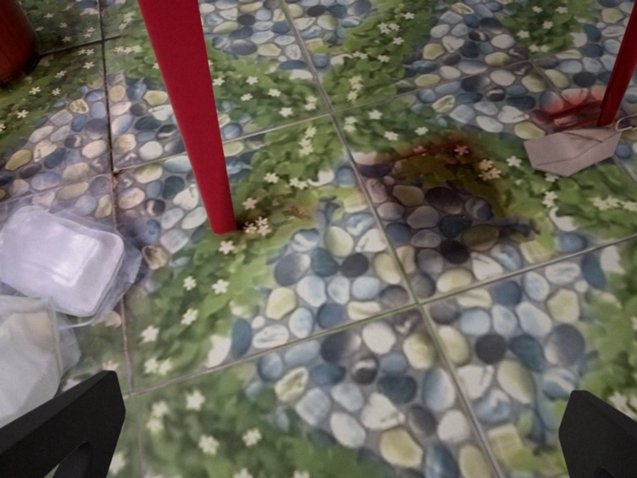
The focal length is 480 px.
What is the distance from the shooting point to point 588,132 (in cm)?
78.0

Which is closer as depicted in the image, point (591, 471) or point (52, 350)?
point (591, 471)

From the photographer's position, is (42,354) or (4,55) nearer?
(42,354)

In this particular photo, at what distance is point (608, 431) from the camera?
8.8 centimetres

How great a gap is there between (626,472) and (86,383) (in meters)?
0.103

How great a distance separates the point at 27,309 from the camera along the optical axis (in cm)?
59.9

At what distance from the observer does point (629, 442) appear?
8.2 cm

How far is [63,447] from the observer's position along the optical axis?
8.7 centimetres

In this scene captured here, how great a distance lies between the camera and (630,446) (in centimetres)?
8.2

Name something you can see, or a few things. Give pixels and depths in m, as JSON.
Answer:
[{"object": "folded paper", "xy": [551, 152], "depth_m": 0.765}]

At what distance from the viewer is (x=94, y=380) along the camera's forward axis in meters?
0.099

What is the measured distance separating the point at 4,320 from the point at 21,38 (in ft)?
2.240

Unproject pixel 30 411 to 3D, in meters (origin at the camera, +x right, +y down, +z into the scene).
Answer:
(-0.051, 0.031, 0.085)

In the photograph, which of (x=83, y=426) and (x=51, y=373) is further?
(x=51, y=373)

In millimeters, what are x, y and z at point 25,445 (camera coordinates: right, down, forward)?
(-47, 33, 77)

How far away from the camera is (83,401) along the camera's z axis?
0.093 m
